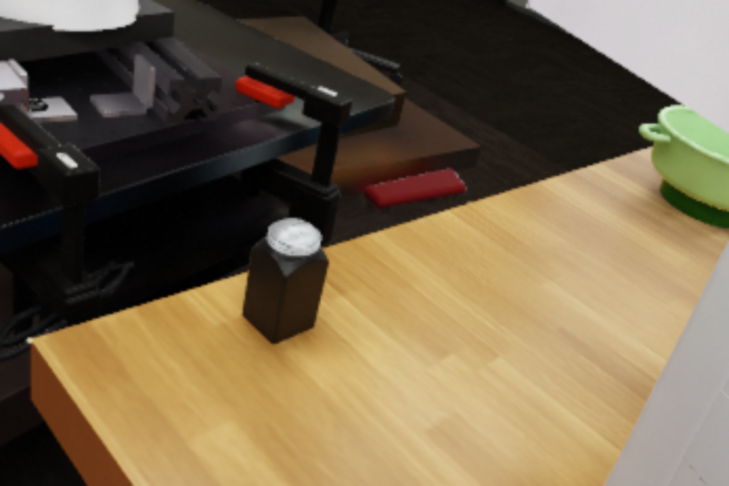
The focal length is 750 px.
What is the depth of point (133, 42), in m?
0.650
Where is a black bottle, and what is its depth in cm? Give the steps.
Location: (275, 306)
Edge pixels: (272, 345), (297, 220)
Span in pixels = sqrt((297 - 272)^2 + (345 - 220)^2) = 127 px
Physical span: about 7.7 cm
Distance = focal length * physical span / span in pixels = 750 * 7.7 / 127 = 45.5 cm
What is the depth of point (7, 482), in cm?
111.2
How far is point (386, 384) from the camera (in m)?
0.435
